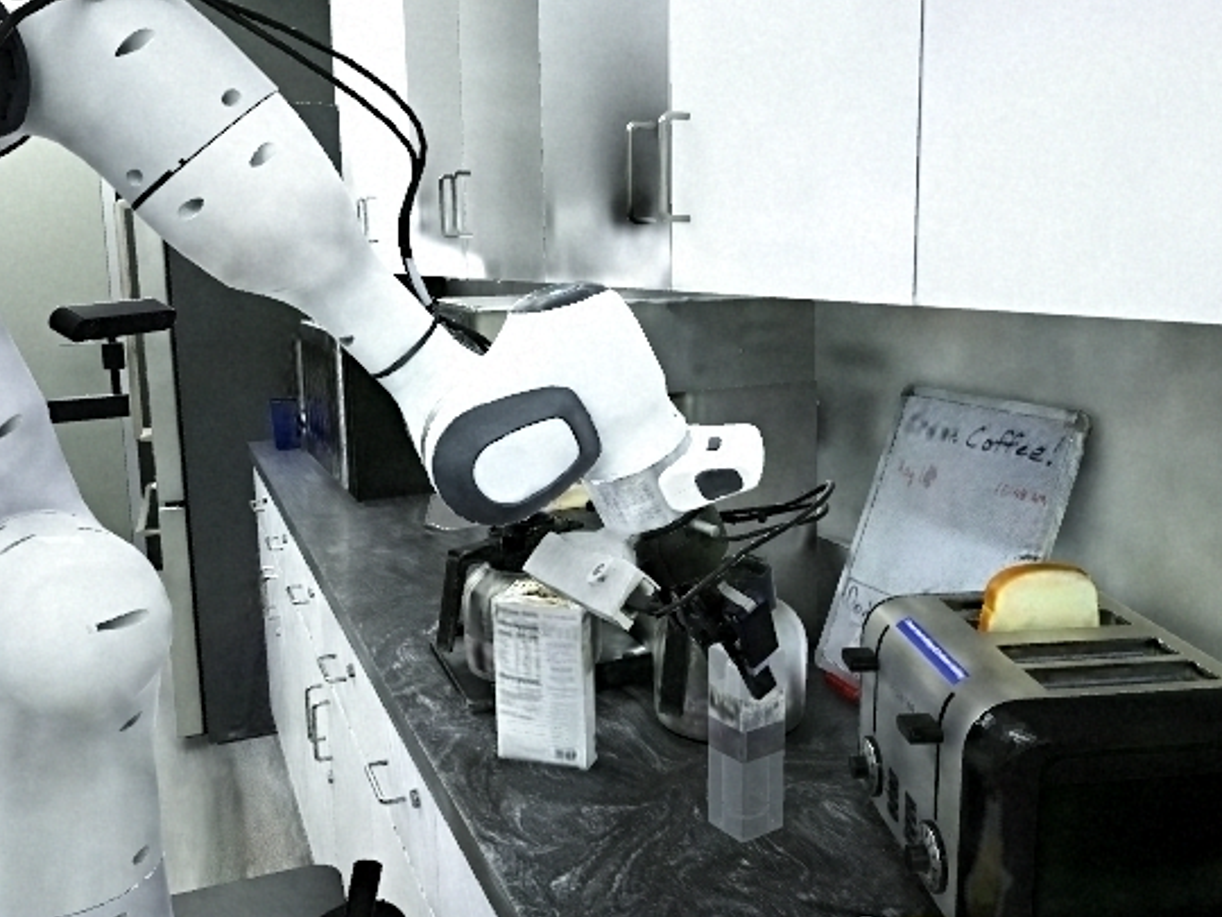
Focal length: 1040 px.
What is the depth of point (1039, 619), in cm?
86.4
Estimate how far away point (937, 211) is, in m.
0.74
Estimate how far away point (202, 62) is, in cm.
57.4
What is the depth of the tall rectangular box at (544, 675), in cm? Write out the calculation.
Actual span ≈ 10.0 cm
Opposite edges: (495, 677), (594, 674)
Apparent span = √((594 - 495)² + (677 - 674)²) = 99 px
Depth = focal length · actual span / apparent span = 1040 · 10.0 / 99 = 105.1 cm
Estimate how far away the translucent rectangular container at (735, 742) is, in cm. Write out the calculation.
Actual span ≈ 6.2 cm
Opposite edges: (708, 742), (785, 742)
Apparent span = 785 - 708 = 77 px
Depth = focal length · actual span / apparent span = 1040 · 6.2 / 77 = 83.7 cm
